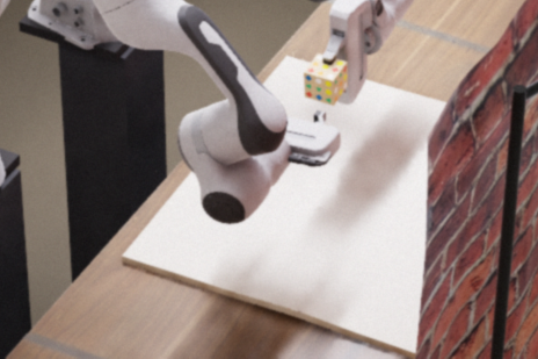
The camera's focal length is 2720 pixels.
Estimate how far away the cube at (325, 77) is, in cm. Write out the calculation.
Physical size ~ 6.2 cm
Endpoints: (319, 100), (329, 65)
Apparent size = sqrt((329 - 319)**2 + (100 - 65)**2) = 36 px
Distance = focal length * physical size / apparent size = 2720 * 6.2 / 36 = 468.4 cm
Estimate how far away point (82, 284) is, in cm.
444.1
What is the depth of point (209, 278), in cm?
443.8
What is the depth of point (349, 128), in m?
4.755
